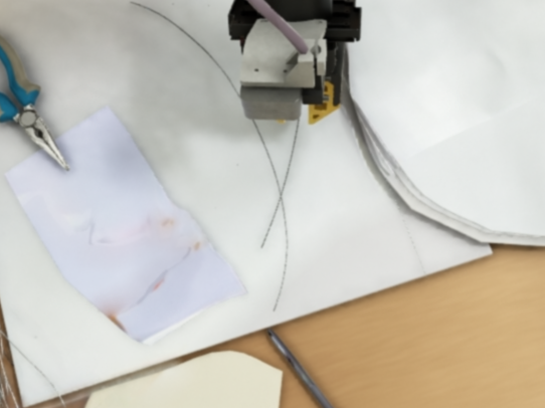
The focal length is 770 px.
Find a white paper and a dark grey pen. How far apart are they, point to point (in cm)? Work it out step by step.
White paper: pixel (105, 194), depth ≈ 67.2 cm
Dark grey pen: pixel (301, 369), depth ≈ 61.6 cm
Gap across the image ≈ 21.7 cm
Depth gap = 67.2 − 61.6 = 5.6 cm
Straight-line distance = √(gap across the image² + depth gap²) = √(21.7² + 5.6²) = 22.4 cm
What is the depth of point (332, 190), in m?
0.662
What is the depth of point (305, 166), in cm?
67.1
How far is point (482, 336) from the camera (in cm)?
62.2
